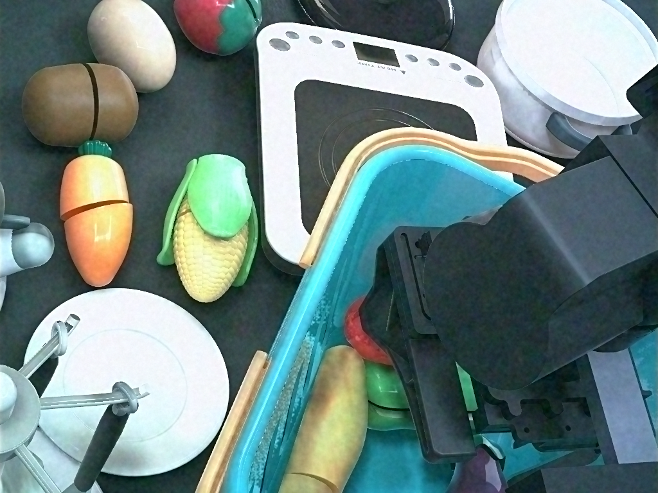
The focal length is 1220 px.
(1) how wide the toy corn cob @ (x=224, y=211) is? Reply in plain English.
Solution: I'd put it at 34 mm.
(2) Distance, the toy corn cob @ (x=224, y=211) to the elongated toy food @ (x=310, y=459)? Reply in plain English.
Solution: It's about 135 mm.
